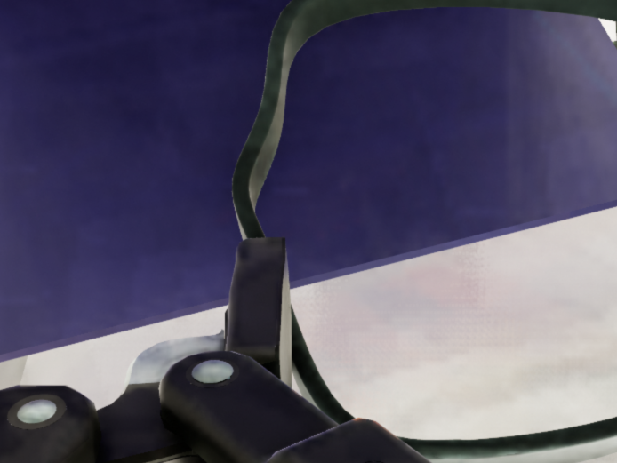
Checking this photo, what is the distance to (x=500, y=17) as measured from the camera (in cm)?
27.0

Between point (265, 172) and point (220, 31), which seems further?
point (220, 31)

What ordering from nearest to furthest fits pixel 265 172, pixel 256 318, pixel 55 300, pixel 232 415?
1. pixel 232 415
2. pixel 256 318
3. pixel 265 172
4. pixel 55 300

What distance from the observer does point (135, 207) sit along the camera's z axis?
0.242 meters

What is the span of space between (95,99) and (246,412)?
0.175m

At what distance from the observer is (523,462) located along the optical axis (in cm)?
14.8

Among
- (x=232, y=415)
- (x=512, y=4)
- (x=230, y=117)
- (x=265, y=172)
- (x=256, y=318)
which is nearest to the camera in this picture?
(x=232, y=415)

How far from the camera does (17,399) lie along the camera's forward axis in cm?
10.8

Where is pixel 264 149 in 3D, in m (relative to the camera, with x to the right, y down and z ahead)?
(-0.008, -0.014, 0.178)

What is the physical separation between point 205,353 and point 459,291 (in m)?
0.175

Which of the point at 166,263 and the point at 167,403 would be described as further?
the point at 166,263

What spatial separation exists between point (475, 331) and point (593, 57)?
78mm

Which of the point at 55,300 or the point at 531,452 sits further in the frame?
the point at 55,300

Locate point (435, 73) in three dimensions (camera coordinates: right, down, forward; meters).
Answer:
(0.033, -0.041, 0.260)

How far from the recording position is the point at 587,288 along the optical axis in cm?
26.4

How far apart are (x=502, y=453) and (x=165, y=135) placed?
0.140 meters

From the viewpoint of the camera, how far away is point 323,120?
0.831 feet

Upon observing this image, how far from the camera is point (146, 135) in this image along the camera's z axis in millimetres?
255

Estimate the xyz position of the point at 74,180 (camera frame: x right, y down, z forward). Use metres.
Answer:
(-0.057, -0.012, 0.248)

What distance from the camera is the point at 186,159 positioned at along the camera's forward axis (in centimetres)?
24.9

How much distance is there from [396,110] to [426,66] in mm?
17

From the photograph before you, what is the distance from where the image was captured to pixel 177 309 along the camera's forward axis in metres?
0.224

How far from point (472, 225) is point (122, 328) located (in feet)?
0.272
